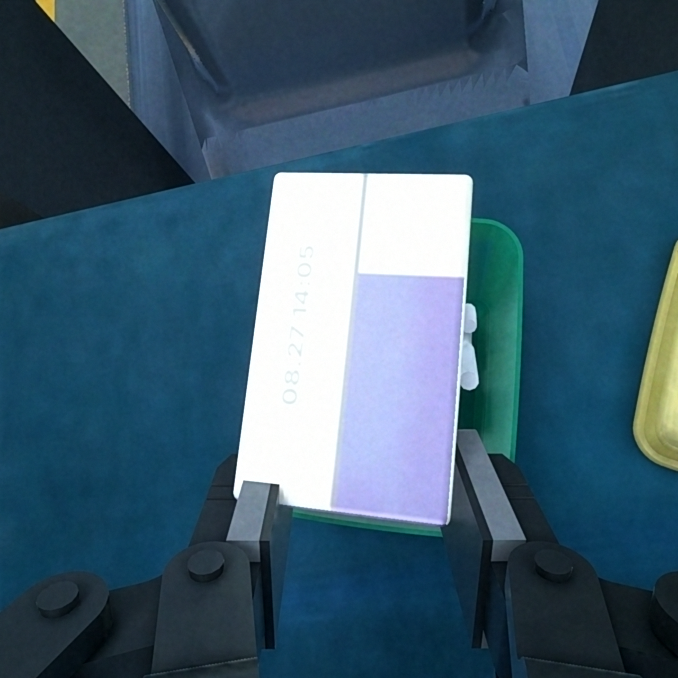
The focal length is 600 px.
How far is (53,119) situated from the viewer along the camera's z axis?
0.388 meters

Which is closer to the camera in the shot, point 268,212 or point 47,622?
point 47,622

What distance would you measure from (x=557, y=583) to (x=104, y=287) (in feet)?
0.723

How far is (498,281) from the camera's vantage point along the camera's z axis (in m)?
0.186

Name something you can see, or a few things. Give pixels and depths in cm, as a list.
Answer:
- white purple box [351, 443]: 10.4 cm

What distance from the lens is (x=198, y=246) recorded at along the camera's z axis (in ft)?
0.811

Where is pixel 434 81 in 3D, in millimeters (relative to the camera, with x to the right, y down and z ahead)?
(68, -185, 427)

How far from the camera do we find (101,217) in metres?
0.261

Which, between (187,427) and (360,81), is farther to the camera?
(360,81)

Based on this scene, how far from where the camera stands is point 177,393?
9.22 inches

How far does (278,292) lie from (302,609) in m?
0.141

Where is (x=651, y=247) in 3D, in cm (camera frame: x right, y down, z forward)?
(11.2, -3.3, 21.3)

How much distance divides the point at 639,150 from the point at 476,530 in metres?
0.186

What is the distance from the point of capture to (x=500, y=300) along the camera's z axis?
18.4 centimetres

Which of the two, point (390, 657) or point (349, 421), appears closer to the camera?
point (349, 421)

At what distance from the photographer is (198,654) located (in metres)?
0.070

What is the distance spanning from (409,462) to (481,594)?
0.076ft

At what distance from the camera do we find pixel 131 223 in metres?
0.256
